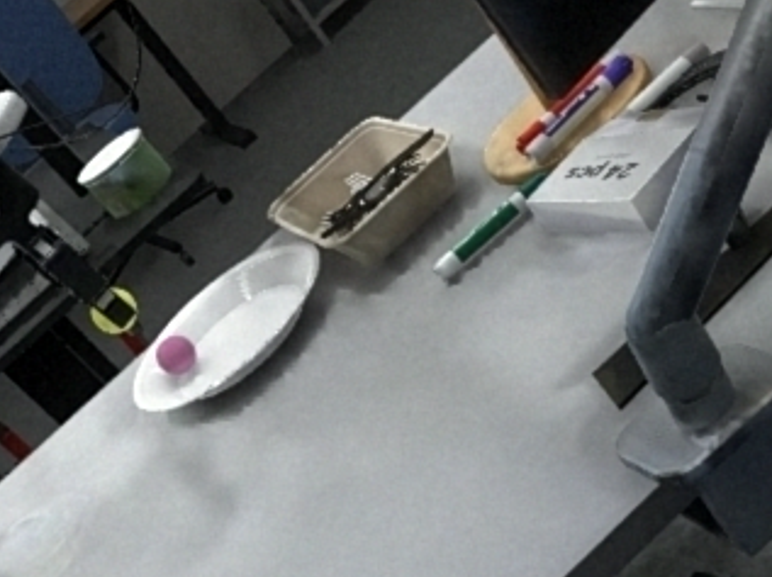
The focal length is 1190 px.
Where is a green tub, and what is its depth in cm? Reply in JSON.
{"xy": [132, 178], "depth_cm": 151.7}
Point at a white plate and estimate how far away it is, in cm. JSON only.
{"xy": [232, 339], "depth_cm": 117.3}
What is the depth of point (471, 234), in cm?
97.8
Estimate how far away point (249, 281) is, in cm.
122.4
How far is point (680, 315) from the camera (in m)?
0.607
